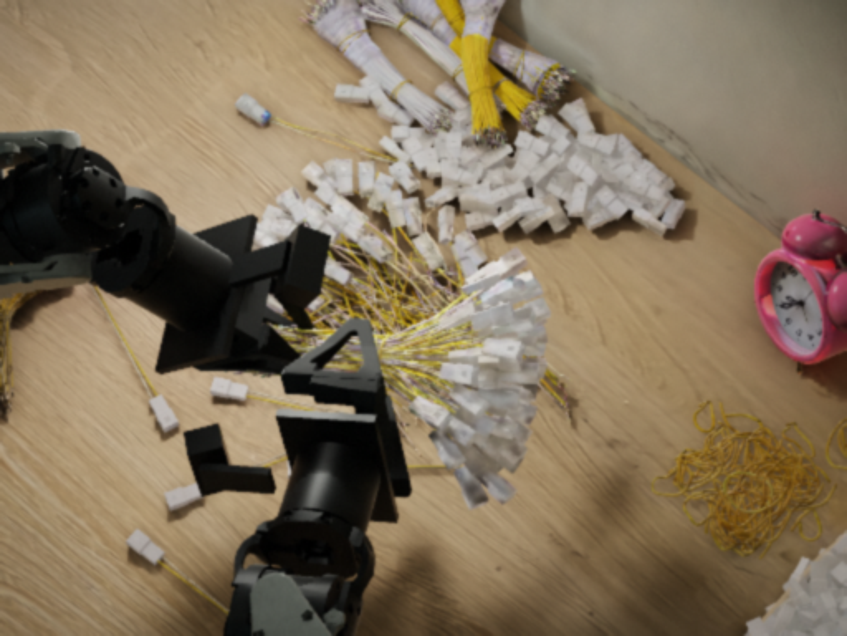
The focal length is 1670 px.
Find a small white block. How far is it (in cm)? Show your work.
Location: (392, 108)
Opposite edges: (380, 106), (412, 122)
Size in the image = sqrt((412 - 380)^2 + (122 - 106)^2) = 36 px
Physical size: about 3.0 cm
Distance = focal length * physical size / size in the image = 1670 * 3.0 / 36 = 139.2 cm
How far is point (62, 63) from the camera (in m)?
1.38
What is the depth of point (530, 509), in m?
1.23
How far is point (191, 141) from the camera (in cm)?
135.7
